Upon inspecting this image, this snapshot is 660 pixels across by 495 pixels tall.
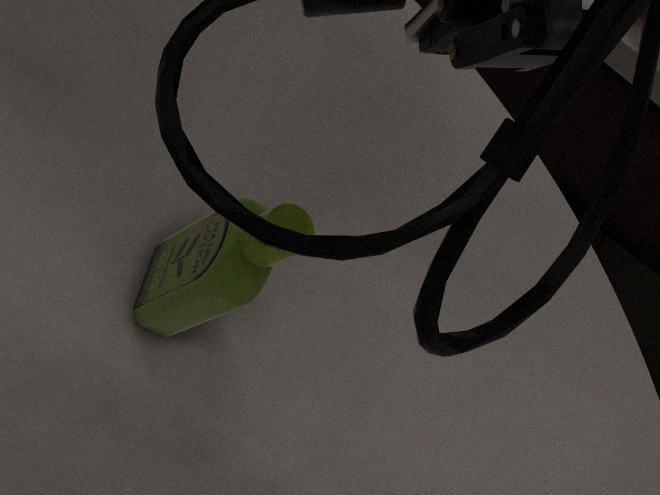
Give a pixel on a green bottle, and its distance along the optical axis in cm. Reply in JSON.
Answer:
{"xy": [204, 291], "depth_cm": 51.8}

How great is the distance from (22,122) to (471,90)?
0.246 meters

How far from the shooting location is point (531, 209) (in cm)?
71.2

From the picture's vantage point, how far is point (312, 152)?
2.123ft

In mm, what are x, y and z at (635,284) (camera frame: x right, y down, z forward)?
(343, 42, 1519)

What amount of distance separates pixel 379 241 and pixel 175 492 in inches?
12.64

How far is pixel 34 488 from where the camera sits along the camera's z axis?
544 mm

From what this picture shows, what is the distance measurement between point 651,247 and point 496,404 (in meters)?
0.336

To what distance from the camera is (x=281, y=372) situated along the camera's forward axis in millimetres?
614

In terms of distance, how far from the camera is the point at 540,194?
28.26 inches

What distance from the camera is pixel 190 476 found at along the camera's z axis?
0.580m

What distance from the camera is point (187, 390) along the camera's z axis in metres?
0.588

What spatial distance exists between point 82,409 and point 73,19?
17.1 cm

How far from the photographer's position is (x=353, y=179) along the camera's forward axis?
0.656 meters

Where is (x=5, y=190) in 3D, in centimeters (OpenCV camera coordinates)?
(-13.5, -2.4, 56.3)

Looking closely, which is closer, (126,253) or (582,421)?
(126,253)

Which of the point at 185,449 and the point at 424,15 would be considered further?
the point at 185,449

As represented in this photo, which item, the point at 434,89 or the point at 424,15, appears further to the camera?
the point at 434,89
